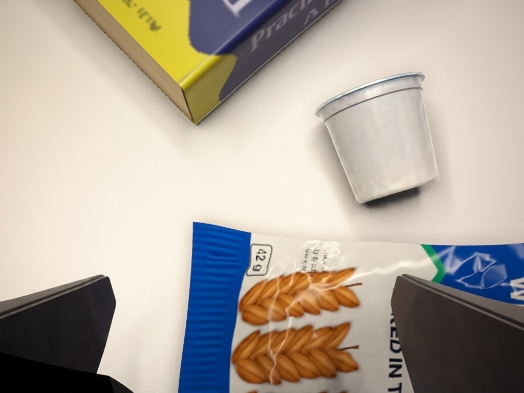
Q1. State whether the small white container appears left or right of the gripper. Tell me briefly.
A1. Confirmed: right.

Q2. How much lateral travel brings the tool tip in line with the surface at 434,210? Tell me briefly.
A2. Approximately 0.085 m right.

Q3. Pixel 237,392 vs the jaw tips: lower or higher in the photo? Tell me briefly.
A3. Pixel 237,392 is lower in the photo.

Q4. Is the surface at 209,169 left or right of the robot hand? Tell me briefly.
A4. Left for the surface at 209,169.

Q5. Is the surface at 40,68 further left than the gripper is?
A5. Yes

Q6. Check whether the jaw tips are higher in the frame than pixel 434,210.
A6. No.

